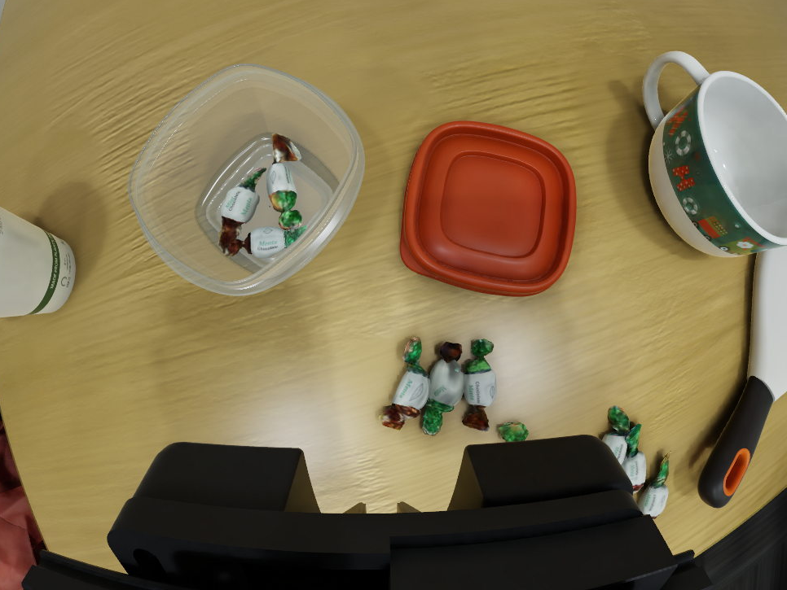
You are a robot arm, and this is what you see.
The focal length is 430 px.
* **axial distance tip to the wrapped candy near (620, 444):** 7.8cm.
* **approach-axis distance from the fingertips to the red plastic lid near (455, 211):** 15.7cm.
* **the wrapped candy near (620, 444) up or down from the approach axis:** Down.
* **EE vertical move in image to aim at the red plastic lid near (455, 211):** Up.
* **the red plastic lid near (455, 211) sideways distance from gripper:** 4.8cm to the right.
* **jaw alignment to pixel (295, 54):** 6.3cm to the left, then 19.7cm up.
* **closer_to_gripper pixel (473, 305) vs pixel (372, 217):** Pixel (473, 305).
